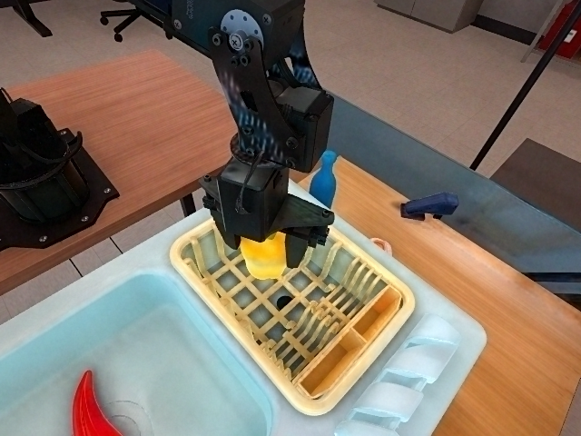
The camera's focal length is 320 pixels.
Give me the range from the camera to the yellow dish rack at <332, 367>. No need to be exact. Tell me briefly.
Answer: Somewhere near 26 cm.
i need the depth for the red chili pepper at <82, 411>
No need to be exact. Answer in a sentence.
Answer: It's 24 cm away.
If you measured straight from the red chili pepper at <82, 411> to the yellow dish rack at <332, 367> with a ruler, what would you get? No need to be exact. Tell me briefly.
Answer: About 19 cm, straight-line.
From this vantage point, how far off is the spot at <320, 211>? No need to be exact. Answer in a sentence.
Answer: The depth is 22 cm.
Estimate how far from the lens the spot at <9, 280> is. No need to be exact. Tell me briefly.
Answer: Roughly 37 cm.
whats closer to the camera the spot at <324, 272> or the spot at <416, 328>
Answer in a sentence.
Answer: The spot at <416, 328> is closest.
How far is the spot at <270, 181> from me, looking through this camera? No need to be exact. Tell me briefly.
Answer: Roughly 17 cm from the viewpoint.
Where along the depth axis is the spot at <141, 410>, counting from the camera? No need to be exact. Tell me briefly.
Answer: Around 26 cm.
